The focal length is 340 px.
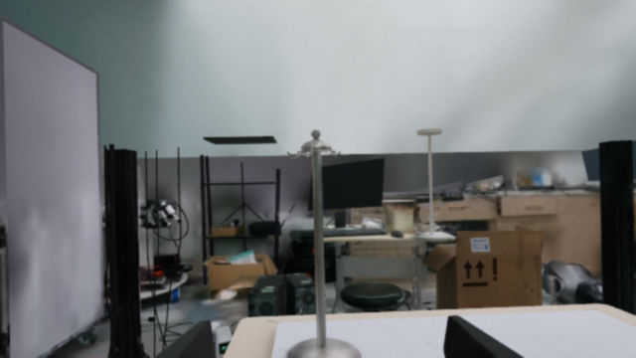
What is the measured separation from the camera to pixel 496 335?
71.4 cm

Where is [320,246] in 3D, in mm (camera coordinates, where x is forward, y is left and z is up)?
(637, -5, -127)

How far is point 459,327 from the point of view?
0.092 m

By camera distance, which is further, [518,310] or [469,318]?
[518,310]

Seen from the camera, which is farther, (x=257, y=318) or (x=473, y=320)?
(x=257, y=318)

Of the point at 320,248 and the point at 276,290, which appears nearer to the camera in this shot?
the point at 320,248

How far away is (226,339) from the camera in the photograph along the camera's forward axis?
1784 mm

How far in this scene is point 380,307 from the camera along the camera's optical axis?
152.5 cm

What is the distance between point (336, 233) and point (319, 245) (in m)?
1.437

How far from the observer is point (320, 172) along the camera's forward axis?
64.1cm

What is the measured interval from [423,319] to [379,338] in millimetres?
154

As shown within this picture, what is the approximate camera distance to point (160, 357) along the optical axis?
76mm

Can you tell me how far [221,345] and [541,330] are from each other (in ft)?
5.006

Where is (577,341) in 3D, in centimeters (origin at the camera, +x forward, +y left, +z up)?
(68.1, -52.6, -32.9)

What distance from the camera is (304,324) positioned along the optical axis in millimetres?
791

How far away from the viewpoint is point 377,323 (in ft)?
2.584

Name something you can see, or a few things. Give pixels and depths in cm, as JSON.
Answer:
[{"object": "black stool", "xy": [374, 300], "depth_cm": 153.1}, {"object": "metal utensil stand", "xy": [304, 348], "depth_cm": 63.8}, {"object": "keyboard", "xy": [350, 233], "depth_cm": 205.4}]

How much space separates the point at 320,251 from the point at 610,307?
849 mm
